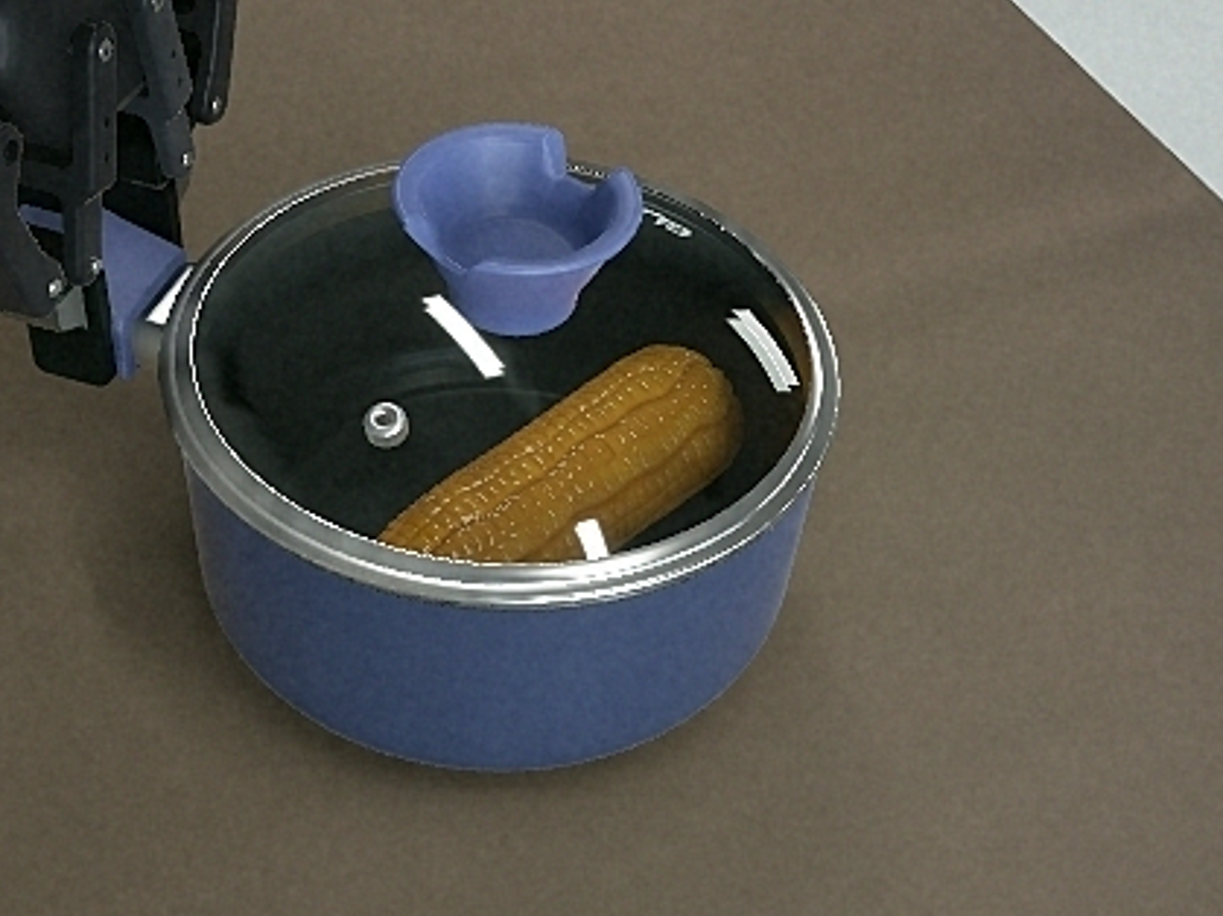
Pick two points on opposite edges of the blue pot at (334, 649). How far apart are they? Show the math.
Physical size ≈ 14.3 cm
Edges: (213, 607), (770, 627)
Size in the image = √((770 - 213)² + (627 - 607)²) = 557 px
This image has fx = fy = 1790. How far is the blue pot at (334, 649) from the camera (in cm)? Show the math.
Distance from the camera = focal length · physical size / size in the image = 1790 · 14.3 / 557 = 46.0 cm
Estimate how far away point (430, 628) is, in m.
0.415
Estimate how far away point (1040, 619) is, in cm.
53.3
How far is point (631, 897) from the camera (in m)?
0.449
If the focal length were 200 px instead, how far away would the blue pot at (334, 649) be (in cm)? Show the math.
Distance from the camera = focal length · physical size / size in the image = 200 · 14.3 / 557 = 5.1 cm
